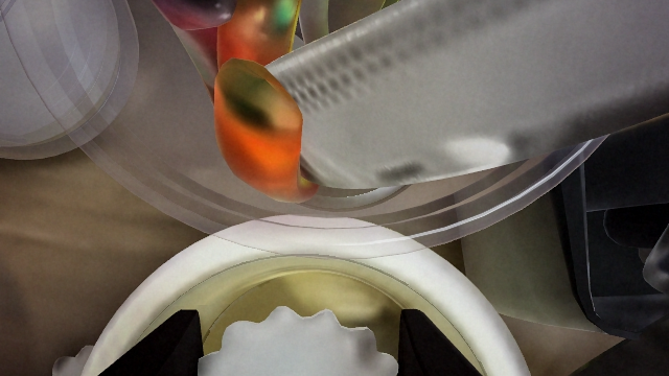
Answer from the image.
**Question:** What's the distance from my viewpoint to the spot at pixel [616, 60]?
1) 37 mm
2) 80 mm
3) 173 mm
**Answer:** 2

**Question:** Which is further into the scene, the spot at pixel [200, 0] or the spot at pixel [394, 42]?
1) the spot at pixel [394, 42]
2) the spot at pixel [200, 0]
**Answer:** 2

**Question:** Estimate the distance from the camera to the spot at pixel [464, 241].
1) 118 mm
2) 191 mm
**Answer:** 2

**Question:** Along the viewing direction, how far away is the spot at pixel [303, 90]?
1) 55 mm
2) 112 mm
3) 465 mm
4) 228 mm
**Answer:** 2

